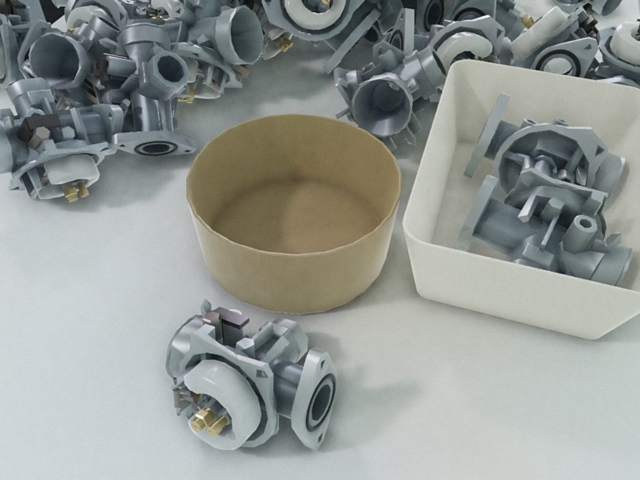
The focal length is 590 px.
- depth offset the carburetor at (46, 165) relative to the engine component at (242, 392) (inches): 4
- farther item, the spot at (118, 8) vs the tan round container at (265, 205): spot at (118, 8)
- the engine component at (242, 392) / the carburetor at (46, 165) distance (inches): 8
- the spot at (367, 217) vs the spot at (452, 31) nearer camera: spot at (367, 217)
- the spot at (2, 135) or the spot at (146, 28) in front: spot at (2, 135)
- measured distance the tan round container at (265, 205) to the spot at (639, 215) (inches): 8
